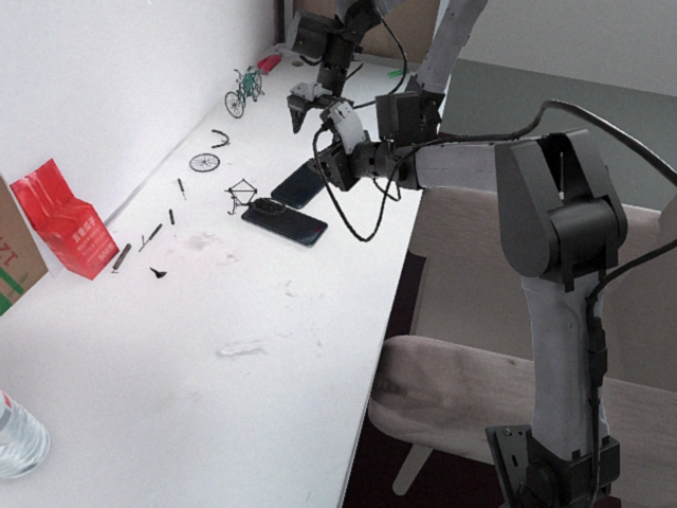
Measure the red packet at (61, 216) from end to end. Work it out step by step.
Physical span: about 20.0 cm
Edge pixels: (27, 175), (104, 267)
Span in the image = sqrt((104 - 27)^2 + (267 - 175)^2) = 120 px
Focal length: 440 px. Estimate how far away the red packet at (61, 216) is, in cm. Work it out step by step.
Distance from the camera = focal length * physical span / span in the image = 440 * 20.0 / 120 = 73.3 cm
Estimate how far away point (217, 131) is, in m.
1.09
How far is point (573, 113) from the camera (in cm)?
31.1
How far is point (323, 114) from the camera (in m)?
0.71
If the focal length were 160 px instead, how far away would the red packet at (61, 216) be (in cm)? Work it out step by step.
Distance from the camera = focal length * physical span / span in the image = 160 * 20.0 / 120 = 26.7 cm
